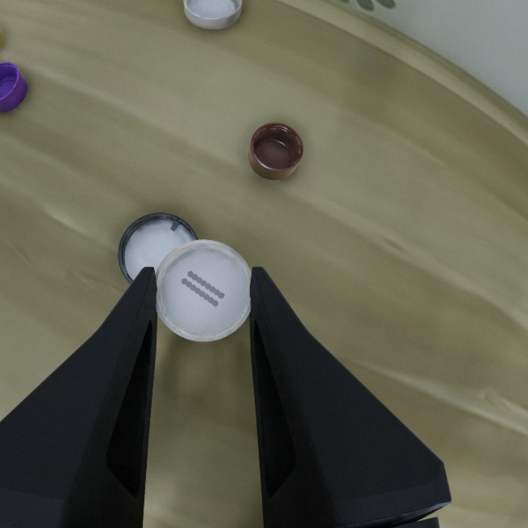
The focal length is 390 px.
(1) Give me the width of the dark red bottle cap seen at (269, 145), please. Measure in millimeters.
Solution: around 28 millimeters
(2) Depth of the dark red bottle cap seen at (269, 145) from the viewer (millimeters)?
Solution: around 225 millimeters
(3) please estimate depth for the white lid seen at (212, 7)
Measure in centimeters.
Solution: around 24.3 centimeters
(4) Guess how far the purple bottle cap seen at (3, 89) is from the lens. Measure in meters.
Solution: around 0.234 meters
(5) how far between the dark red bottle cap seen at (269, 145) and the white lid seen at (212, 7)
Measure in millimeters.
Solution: around 113 millimeters
